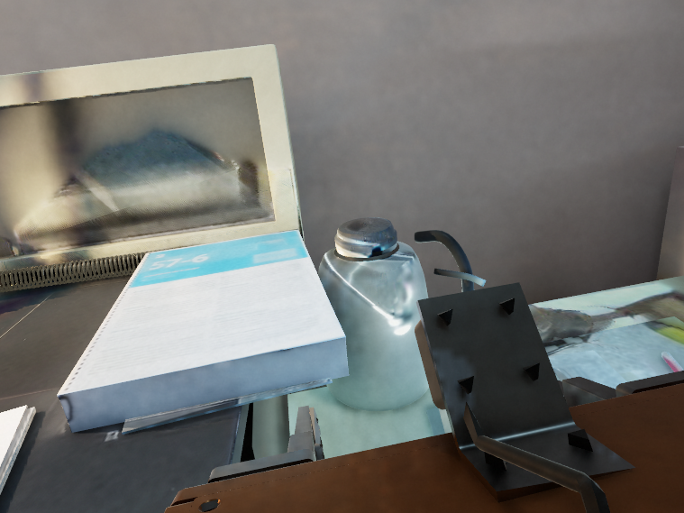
- Estimate how far from the lens the black spiral binding coils at <6, 289> is. Answer in a sentence.
- I'd say 59.8 cm.
- How far is the point at <526, 370> from me, looking through this camera? Answer in a sentence.
- Its depth is about 10.1 cm.
- how far the point at <229, 263> from the black spiral binding coils at <6, 289>
Answer in a sentence.
- I'd say 34.5 cm.
- What's the camera's distance to the point at <229, 263>? Answer in a sentence.
- The depth is 51.3 cm.
- What's the depth to the point at <242, 61>? Tell me briefly.
- 56.9 cm.
- Depth estimate for the point at <59, 264>, please. Tell me briefly.
- Close to 60.9 cm.
